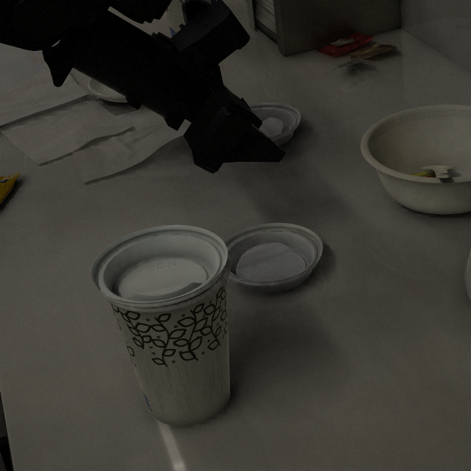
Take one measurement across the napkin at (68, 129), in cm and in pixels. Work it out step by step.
Actual size ~ 12.2 cm
Endpoints: (16, 147), (114, 115)
Size in pixels = sqrt((114 - 16)**2 + (147 - 115)**2) = 103 px
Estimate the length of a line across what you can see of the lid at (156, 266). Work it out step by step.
Actual size ~ 9.2 cm
Endpoints: (91, 278), (227, 255)
Size in pixels = sqrt((227 - 91)**2 + (278 - 255)**2) = 138 px
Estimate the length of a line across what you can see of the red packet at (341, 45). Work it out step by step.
Actual size ~ 6.4 cm
Endpoints: (324, 53), (368, 34)
Size in pixels = sqrt((368 - 324)**2 + (53 - 34)**2) = 48 px
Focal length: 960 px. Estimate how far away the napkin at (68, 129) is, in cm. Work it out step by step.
Depth = focal length * actual size / size in pixels = 960 * 12.2 / 103 = 113.7 cm
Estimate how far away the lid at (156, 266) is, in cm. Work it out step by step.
Depth = focal length * actual size / size in pixels = 960 * 9.2 / 138 = 64.0 cm
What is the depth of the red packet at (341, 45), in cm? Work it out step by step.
Depth = focal length * actual size / size in pixels = 960 * 6.4 / 48 = 128.0 cm
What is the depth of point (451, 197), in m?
0.835
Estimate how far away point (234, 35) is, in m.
0.822
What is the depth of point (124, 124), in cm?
110.7
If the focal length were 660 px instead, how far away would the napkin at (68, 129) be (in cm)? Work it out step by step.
Depth = focal length * actual size / size in pixels = 660 * 12.2 / 103 = 78.2 cm
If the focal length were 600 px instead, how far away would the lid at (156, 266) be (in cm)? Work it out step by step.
Depth = focal length * actual size / size in pixels = 600 * 9.2 / 138 = 40.0 cm
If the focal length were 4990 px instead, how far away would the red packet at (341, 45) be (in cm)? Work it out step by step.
Depth = focal length * actual size / size in pixels = 4990 * 6.4 / 48 = 665.3 cm
